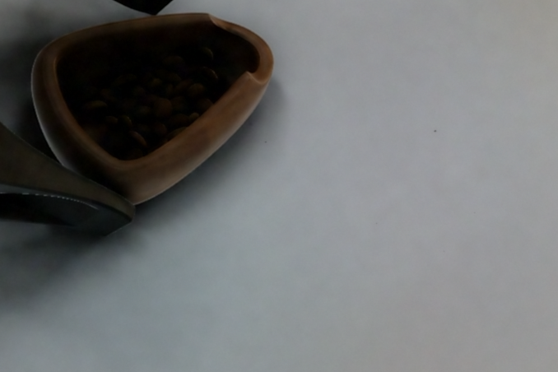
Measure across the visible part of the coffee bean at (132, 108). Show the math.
Actual span ≈ 1.6 cm
Endpoints: (118, 104), (154, 116)
Span in pixels = √((154 − 118)² + (116 − 104)²) = 38 px
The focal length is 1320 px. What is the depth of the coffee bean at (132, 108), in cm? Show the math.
Depth = focal length × actual span ÷ span in pixels = 1320 × 1.6 ÷ 38 = 55.6 cm
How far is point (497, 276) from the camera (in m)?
0.497
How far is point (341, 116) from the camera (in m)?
0.533
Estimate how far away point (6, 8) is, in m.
0.560
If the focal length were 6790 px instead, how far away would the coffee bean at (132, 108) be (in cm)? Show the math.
Depth = focal length × actual span ÷ span in pixels = 6790 × 1.6 ÷ 38 = 285.9 cm
